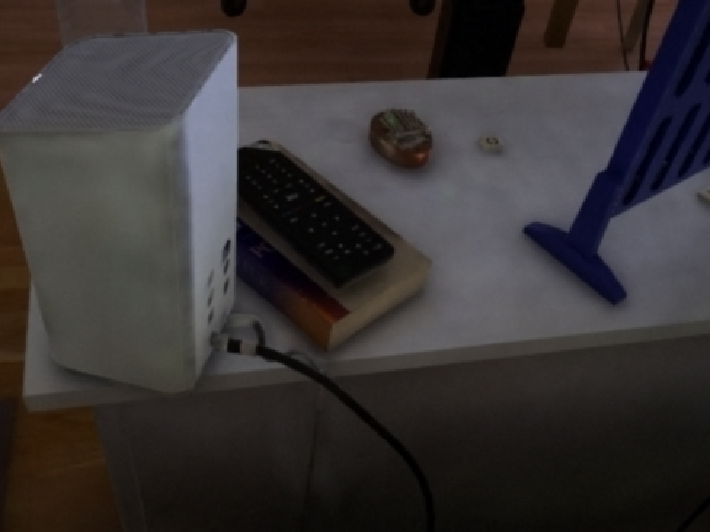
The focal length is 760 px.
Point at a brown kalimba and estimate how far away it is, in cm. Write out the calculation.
Position in the image: (413, 146)
Endpoints: (368, 133), (433, 142)
Span in pixels = sqrt((433 - 368)^2 + (142 - 133)^2) = 66 px
True span ≈ 6.1 cm
Depth = focal length * true span / span in pixels = 760 * 6.1 / 66 = 70.2 cm
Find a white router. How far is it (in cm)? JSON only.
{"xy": [163, 256], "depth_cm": 40.5}
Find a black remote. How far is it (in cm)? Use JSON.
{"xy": [316, 240], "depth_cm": 54.2}
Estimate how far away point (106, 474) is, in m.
1.150
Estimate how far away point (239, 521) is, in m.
0.708
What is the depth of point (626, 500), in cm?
86.0
